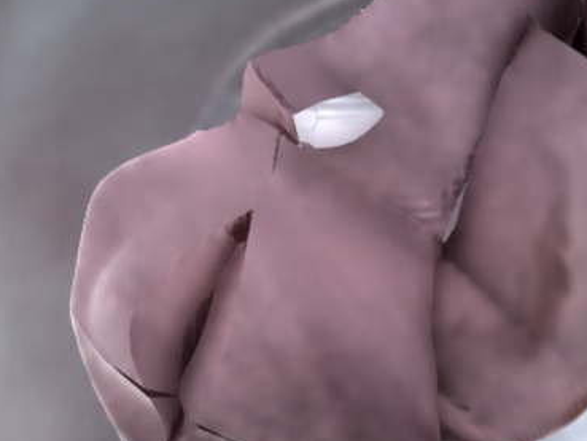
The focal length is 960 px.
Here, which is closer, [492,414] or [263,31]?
[492,414]

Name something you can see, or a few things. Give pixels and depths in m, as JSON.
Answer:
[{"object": "pink cloth", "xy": [285, 295], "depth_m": 0.149}]

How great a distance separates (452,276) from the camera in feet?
0.546

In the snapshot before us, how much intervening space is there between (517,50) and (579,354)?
0.051m

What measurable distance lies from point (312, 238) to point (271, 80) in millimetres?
30

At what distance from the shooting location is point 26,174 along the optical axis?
20.9cm

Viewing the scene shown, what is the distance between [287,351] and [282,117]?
0.042 metres

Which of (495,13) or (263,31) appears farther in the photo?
(263,31)

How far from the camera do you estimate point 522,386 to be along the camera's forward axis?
161 millimetres

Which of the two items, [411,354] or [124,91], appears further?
[124,91]

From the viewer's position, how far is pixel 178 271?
147 millimetres

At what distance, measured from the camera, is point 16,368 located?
0.212 meters

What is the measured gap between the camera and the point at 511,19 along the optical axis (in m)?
0.153

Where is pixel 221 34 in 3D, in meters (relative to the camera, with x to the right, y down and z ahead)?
(-0.017, -0.043, 0.220)

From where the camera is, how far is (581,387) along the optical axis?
0.162 metres

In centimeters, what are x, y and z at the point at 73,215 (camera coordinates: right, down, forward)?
(-5.1, -0.1, 22.1)

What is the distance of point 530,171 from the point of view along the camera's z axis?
15.2 centimetres

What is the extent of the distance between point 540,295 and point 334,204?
37 millimetres
